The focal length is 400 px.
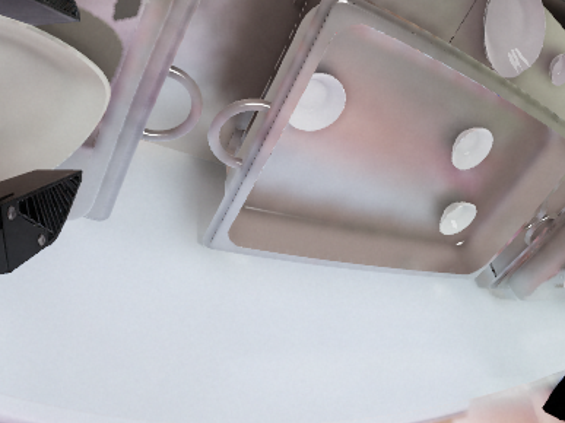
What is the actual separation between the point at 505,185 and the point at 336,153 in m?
0.360

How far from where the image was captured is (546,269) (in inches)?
26.94

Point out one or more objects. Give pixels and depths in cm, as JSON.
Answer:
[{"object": "steel chafing dish", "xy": [390, 132], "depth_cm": 50.3}]

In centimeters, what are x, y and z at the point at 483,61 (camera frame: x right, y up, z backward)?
(36.1, 24.1, -61.4)

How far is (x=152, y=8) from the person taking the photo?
21.8cm

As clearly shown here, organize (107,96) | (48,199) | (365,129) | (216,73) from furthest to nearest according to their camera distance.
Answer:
(216,73), (365,129), (107,96), (48,199)

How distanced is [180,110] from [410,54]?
0.332 meters

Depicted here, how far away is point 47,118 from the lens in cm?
25.1

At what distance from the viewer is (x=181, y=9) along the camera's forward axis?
27.5 cm

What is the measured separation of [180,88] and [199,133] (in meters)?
0.084

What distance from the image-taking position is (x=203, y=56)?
51.1 cm

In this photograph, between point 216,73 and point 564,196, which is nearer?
point 216,73

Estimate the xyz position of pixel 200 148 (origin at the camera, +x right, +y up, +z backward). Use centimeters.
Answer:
(-12.8, 9.9, -61.9)

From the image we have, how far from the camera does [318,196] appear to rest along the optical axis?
1.828ft

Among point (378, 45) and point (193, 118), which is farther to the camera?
point (378, 45)

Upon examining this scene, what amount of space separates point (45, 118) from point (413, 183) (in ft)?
1.624

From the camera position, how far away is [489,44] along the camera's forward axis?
1.909 feet

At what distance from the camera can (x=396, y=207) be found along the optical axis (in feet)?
2.012
